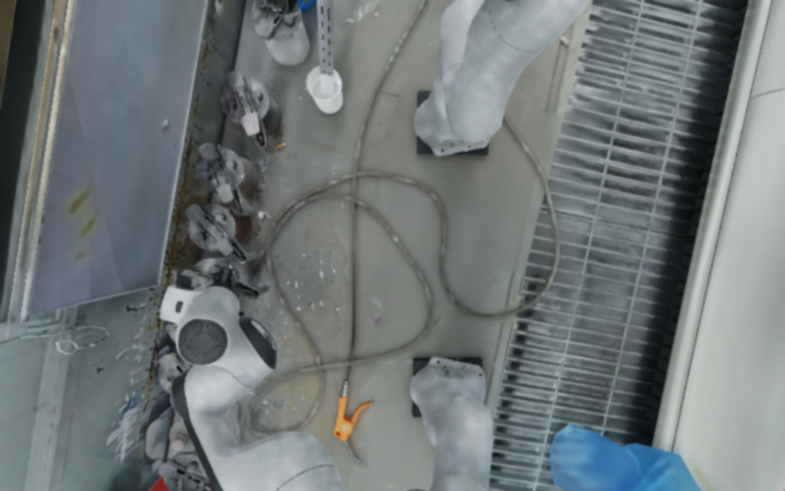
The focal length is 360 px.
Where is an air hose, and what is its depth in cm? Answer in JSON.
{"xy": [269, 239], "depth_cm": 100.3}
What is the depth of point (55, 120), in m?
0.420
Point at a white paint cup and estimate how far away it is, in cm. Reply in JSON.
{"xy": [327, 107], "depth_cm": 95.5}
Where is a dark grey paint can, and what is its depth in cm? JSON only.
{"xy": [255, 101], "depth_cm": 87.0}
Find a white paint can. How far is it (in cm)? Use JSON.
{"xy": [291, 36], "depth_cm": 83.6}
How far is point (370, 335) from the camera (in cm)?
105.6
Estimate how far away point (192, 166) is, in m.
0.886
